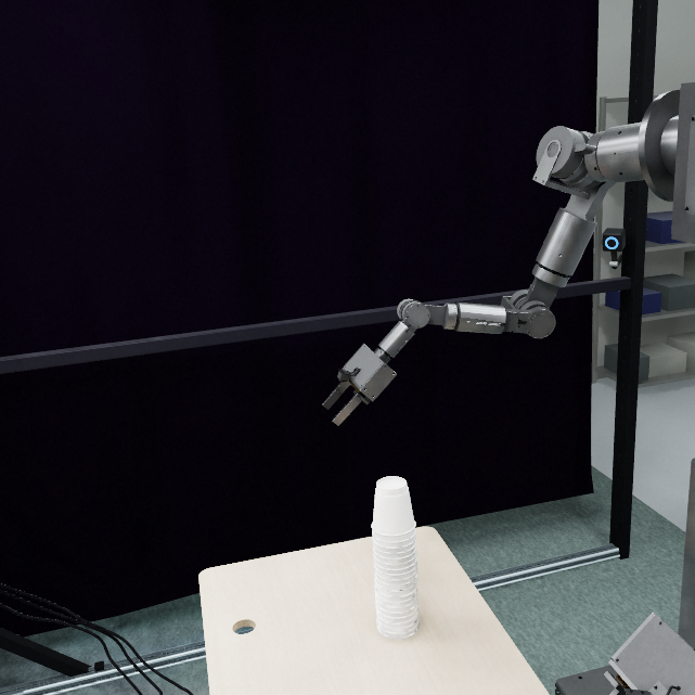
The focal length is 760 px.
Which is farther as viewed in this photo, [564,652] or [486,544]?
[486,544]

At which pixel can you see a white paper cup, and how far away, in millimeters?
(385, 519), 1470 millimeters

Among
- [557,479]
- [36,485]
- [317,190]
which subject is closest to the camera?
[36,485]

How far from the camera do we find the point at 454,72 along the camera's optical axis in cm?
271.1

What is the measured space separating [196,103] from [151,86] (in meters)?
0.153

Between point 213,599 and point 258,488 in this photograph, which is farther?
point 258,488

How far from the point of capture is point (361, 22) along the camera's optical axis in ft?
8.679

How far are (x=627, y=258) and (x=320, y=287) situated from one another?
44.06 inches

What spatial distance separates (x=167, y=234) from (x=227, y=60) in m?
0.583

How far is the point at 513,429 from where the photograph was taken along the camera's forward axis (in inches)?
127.34

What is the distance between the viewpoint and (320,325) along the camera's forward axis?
2457mm

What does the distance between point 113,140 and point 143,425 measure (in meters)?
0.919

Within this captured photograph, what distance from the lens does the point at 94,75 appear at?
2.268 m

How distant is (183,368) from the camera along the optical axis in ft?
8.529

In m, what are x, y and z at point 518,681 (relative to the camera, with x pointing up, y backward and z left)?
(-0.617, -1.399, -0.317)

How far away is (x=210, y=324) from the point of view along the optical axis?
259.4 centimetres

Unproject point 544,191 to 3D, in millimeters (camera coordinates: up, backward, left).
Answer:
(610, -2968, -771)

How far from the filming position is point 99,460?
101.87 inches
